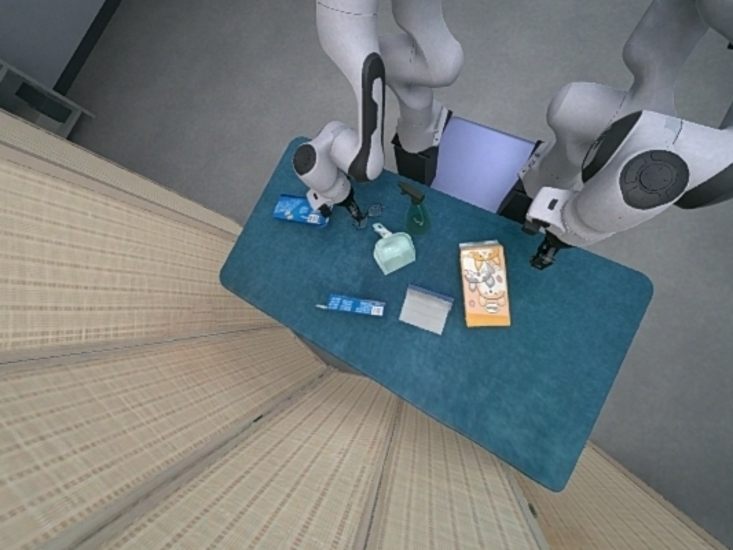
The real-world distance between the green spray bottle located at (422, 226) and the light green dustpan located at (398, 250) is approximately 158 millimeters.
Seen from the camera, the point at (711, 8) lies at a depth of 329 millimeters.
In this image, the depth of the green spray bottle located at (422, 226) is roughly 887 millimeters.
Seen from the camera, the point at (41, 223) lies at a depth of 703 millimeters.
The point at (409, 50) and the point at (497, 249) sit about 621 millimeters from each other.
